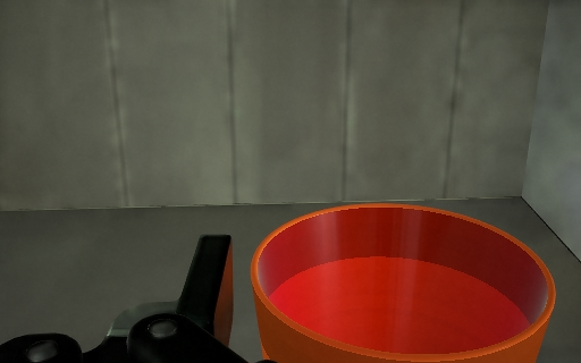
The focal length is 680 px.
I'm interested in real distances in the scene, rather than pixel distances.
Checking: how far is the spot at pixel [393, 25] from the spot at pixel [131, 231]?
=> 18.4 centimetres or so.
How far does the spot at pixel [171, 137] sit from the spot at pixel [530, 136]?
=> About 21.2 centimetres, straight-line.
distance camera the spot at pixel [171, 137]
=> Somewhere near 39.4 centimetres.
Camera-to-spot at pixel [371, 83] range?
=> Somewhere near 38.9 centimetres.
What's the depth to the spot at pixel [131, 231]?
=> I'd estimate 37.9 centimetres.
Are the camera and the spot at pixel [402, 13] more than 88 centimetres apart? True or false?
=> false
